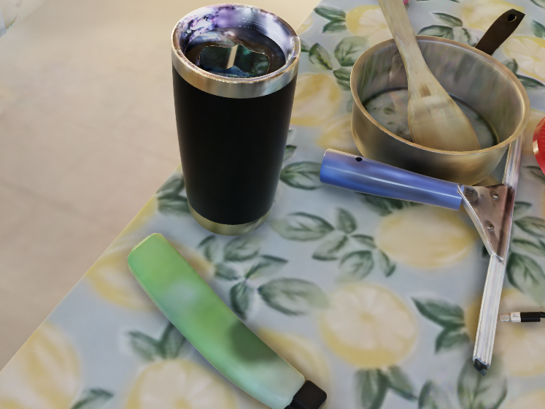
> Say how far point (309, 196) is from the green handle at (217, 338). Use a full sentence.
Measured point to point, point (309, 196) and the green handle at (217, 338) are 18 cm apart.
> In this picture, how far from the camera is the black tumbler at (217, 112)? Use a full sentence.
Along the camera's viewing axis, the black tumbler at (217, 112) is 50 cm out.
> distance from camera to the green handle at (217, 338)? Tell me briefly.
The depth of the green handle at (217, 338) is 52 cm.
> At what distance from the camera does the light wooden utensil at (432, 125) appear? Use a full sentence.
The range from the camera to the light wooden utensil at (432, 125) is 68 cm.
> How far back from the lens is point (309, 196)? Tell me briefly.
The camera sees point (309, 196) at a depth of 65 cm.
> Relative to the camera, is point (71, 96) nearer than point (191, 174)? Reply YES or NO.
NO.
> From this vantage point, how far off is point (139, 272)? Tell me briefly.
Point (139, 272) sits 56 cm from the camera.
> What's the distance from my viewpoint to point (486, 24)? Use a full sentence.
The distance between the camera and point (486, 24) comes out to 85 cm.
